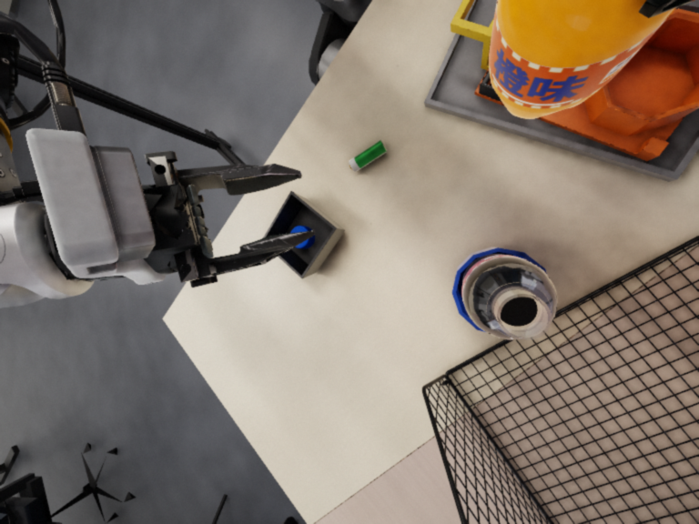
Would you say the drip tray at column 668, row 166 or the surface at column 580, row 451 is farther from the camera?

surface at column 580, row 451

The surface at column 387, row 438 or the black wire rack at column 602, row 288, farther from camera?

surface at column 387, row 438

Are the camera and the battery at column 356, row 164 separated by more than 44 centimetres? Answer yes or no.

no

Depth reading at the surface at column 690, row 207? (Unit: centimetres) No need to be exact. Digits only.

23

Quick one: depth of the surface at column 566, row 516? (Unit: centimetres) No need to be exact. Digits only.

28

